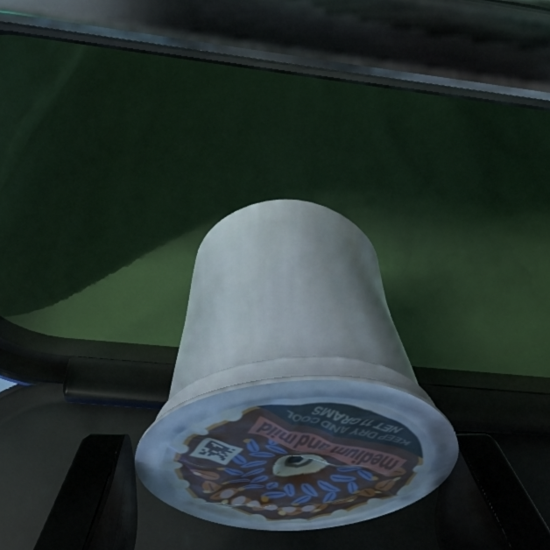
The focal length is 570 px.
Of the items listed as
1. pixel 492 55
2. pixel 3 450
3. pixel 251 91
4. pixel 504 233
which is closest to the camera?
pixel 492 55

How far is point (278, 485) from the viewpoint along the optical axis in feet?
0.312

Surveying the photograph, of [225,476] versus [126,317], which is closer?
[225,476]

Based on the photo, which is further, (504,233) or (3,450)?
(504,233)

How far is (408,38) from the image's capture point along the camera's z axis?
11.7 centimetres

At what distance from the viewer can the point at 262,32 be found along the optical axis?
10.6 centimetres

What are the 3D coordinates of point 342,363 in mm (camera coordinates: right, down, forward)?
(9, 12, 78)

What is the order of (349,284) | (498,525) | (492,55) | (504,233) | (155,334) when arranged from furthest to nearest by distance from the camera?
(504,233) > (155,334) > (492,55) > (349,284) > (498,525)

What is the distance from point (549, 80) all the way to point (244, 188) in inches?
5.62

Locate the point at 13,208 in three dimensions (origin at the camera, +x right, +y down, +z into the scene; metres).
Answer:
(-0.086, -0.022, 0.186)

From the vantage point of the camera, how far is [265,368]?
77 mm

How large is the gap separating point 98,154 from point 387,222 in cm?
12.4

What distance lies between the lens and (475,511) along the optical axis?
0.082 meters

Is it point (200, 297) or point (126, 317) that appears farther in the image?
point (126, 317)

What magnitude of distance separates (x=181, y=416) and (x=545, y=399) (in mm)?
164

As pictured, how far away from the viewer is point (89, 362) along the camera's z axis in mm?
177

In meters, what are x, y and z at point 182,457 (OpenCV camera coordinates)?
(-0.014, 0.027, 0.087)

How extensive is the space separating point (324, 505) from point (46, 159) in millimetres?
164

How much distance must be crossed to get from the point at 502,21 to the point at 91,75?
0.602 ft

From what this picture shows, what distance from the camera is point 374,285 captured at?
0.105 metres

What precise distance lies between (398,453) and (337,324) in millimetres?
22

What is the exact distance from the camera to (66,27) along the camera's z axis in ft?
0.317

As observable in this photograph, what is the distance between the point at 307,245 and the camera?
0.322ft
